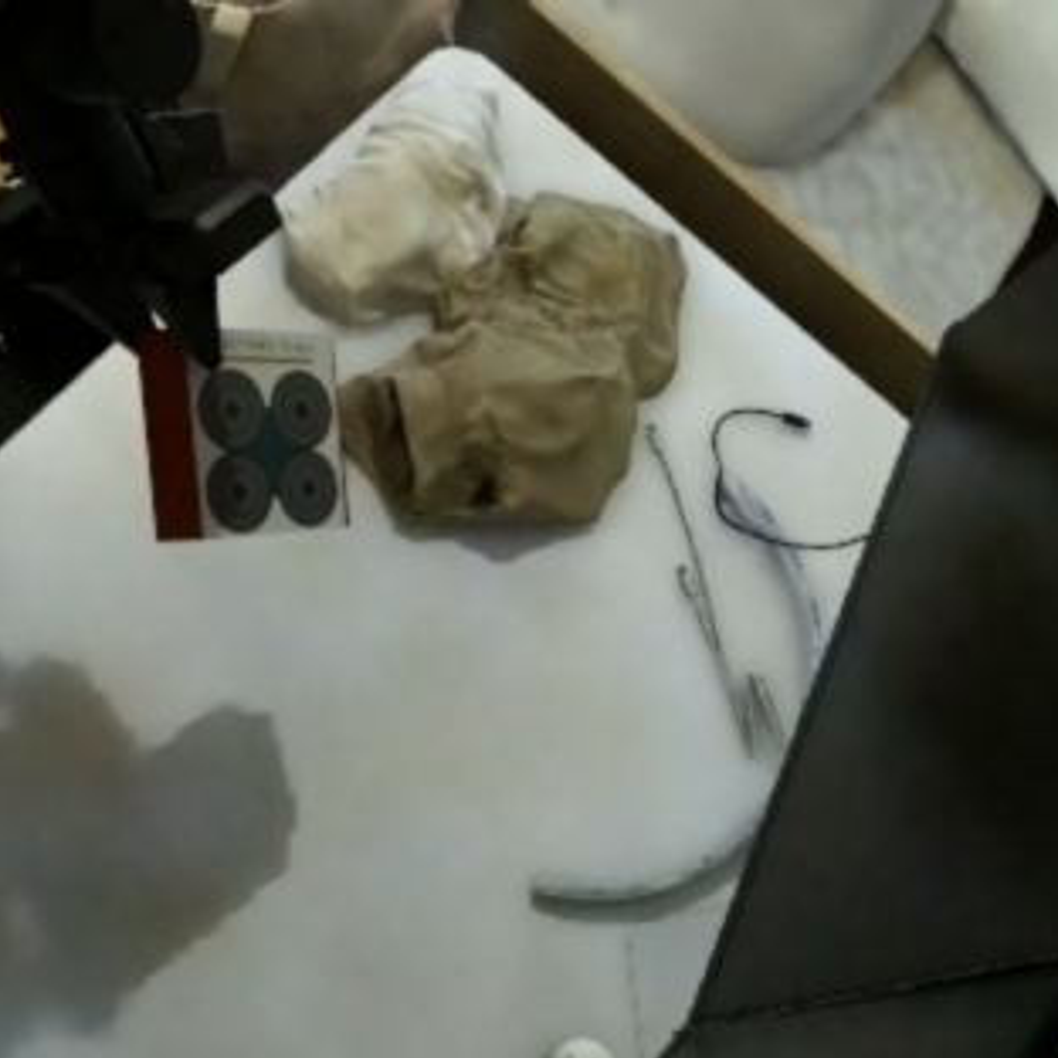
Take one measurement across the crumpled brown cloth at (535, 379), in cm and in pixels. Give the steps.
Physical span ≈ 21.3 cm
Edges: (438, 292), (630, 463)
Span in pixels = √((630 − 438)² + (463 − 292)²) = 257 px
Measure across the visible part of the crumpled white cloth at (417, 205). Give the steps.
Physical span ≈ 12.9 cm
Edges: (359, 149), (478, 264)
Span in pixels = √((478 − 359)² + (264 − 149)²) = 165 px
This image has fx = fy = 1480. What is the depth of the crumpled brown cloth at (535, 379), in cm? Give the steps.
Depth = focal length × physical span / span in pixels = 1480 × 21.3 / 257 = 122.7 cm
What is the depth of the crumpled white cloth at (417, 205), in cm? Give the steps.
Depth = focal length × physical span / span in pixels = 1480 × 12.9 / 165 = 115.7 cm
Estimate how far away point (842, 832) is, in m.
0.874
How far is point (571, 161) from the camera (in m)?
1.352
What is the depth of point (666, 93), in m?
1.844
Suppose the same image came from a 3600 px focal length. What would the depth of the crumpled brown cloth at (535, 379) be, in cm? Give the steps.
Depth = focal length × physical span / span in pixels = 3600 × 21.3 / 257 = 298.4 cm
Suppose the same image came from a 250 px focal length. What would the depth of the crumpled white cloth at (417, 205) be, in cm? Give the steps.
Depth = focal length × physical span / span in pixels = 250 × 12.9 / 165 = 19.5 cm
